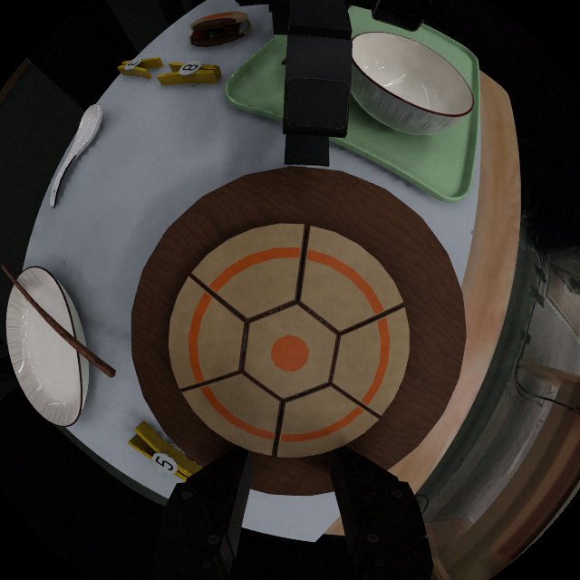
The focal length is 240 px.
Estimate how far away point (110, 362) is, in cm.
18.3
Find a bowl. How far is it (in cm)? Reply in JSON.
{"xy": [389, 63], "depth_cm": 15.5}
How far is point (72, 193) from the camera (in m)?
0.184
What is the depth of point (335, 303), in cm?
11.4
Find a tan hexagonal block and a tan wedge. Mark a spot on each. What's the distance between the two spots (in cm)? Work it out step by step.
Tan hexagonal block: at (279, 354), depth ~ 11.3 cm
Tan wedge: at (256, 410), depth ~ 11.3 cm
Offset across the image ~ 3.3 cm
Depth offset = 11.3 - 11.3 = 0.0 cm
Straight-line distance = sqrt(offset across the image**2 + depth offset**2) = sqrt(3.3**2 + 0.0**2) = 3.3 cm
